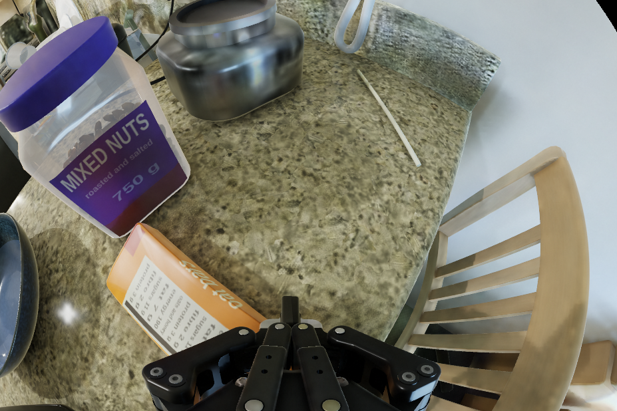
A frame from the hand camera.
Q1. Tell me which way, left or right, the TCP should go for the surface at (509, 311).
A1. right

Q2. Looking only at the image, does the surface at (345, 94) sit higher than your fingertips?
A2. yes

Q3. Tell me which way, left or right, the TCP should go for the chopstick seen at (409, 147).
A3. right

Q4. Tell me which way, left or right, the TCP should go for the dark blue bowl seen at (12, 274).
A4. left

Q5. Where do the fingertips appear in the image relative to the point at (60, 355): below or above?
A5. above

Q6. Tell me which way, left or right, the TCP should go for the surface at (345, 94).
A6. right

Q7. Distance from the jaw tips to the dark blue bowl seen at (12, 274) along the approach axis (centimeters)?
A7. 2

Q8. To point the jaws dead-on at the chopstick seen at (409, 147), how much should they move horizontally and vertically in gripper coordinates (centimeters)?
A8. 13 right / 12 up

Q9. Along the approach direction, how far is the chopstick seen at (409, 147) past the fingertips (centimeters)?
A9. 11

